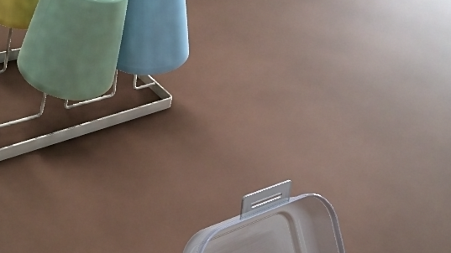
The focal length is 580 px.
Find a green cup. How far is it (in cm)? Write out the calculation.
Pixel: (53, 41)
Edge pixels: (32, 15), (120, 44)
Size in the image = √((120 - 32)² + (44 - 15)²) = 93 px
True size ≈ 6.6 cm
Distance from the camera = focal length × true size / size in the image = 580 × 6.6 / 93 = 41.2 cm
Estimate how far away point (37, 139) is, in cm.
47.9
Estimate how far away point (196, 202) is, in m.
0.470
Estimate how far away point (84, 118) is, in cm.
53.2
